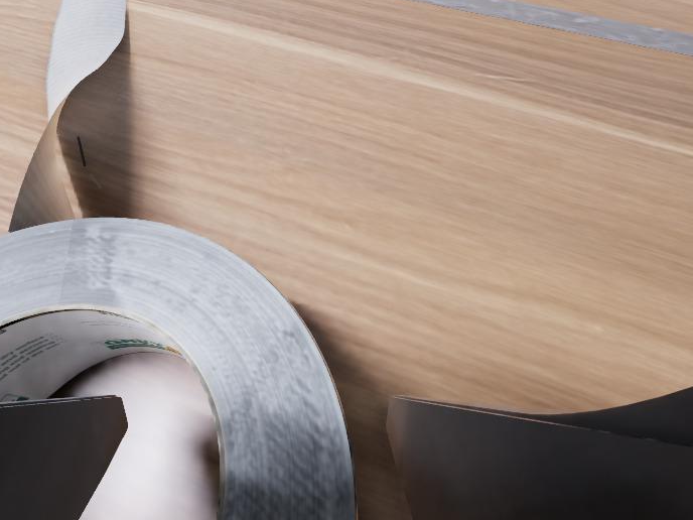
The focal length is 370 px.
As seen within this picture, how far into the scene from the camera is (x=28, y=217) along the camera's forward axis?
0.331ft

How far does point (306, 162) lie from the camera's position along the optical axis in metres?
0.18

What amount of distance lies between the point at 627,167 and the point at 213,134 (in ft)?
0.66

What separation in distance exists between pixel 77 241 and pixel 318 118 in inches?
5.23

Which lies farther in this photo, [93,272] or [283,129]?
[283,129]

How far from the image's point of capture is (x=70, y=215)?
0.448 feet

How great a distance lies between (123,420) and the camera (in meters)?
0.10

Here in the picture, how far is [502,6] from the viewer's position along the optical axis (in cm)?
25.0

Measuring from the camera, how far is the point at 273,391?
0.08m

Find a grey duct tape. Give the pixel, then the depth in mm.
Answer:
[60,286], 87 mm

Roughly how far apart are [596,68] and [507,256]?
14.4cm

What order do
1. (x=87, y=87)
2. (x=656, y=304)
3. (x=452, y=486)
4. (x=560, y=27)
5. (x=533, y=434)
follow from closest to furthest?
(x=533, y=434) → (x=452, y=486) → (x=656, y=304) → (x=87, y=87) → (x=560, y=27)

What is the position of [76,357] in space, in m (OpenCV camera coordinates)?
(-0.090, 0.032, 0.112)

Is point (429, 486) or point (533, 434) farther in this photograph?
point (429, 486)

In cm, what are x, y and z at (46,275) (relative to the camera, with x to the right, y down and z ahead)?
(-7.9, 0.4, 8.8)

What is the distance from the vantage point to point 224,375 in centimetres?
8.3

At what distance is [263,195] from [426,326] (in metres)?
0.09

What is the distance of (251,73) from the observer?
0.661ft
